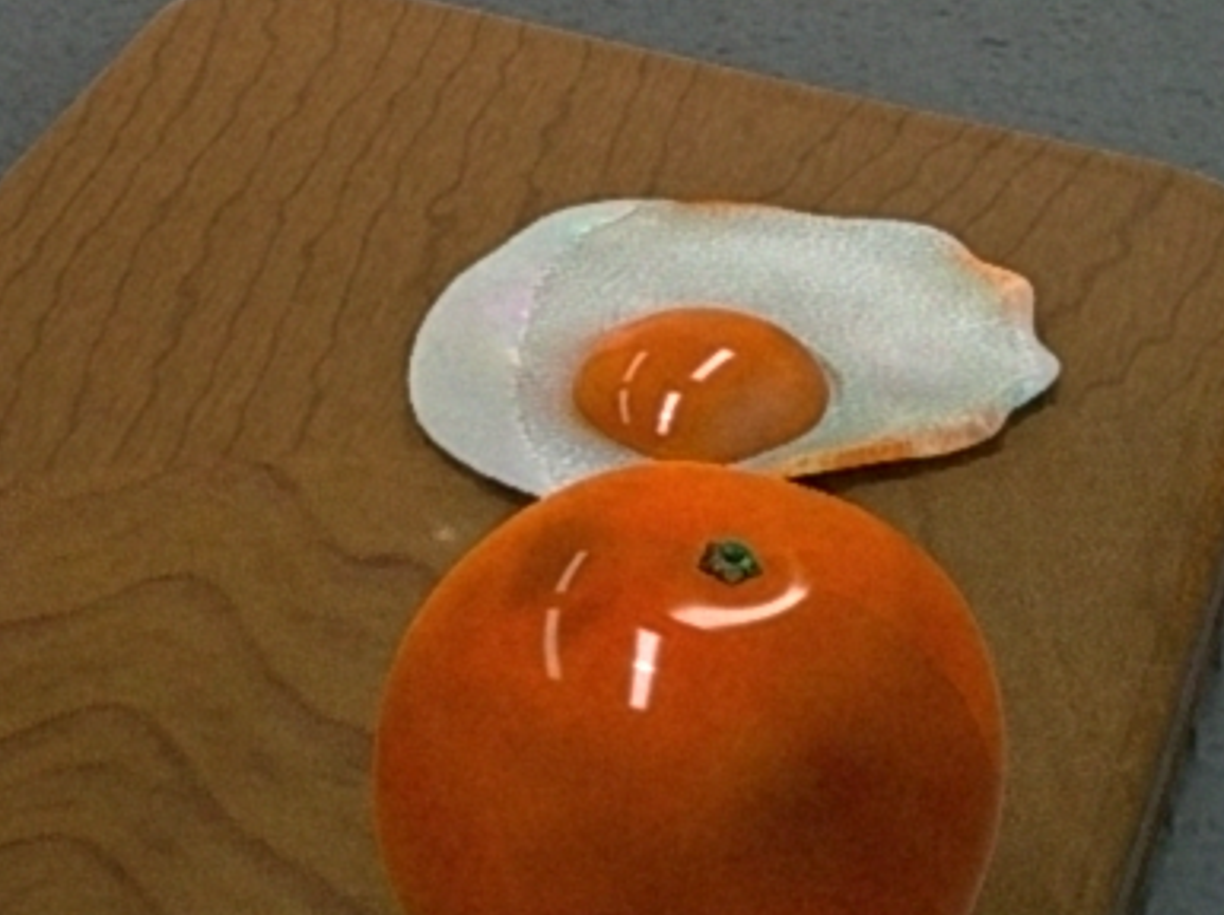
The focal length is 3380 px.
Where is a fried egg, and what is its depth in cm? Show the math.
Position in the image: (678, 303)
Endpoints: (410, 362), (1032, 313)
Apparent size = √((1032 - 410)² + (362 - 313)²) = 624 px
True size ≈ 10.3 cm
Distance = focal length × true size / apparent size = 3380 × 10.3 / 624 = 55.8 cm
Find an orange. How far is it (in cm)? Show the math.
Position in the image: (802, 694)
Endpoints: (381, 706), (991, 859)
Apparent size = √((991 - 381)² + (859 - 706)²) = 629 px
True size ≈ 7.2 cm
Distance = focal length × true size / apparent size = 3380 × 7.2 / 629 = 38.7 cm
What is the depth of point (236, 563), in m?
0.495
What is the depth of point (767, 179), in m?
0.586
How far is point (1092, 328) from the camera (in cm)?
55.2
